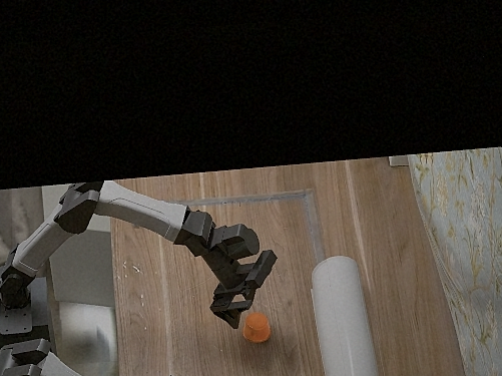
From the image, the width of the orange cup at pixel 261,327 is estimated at 0.06 m.
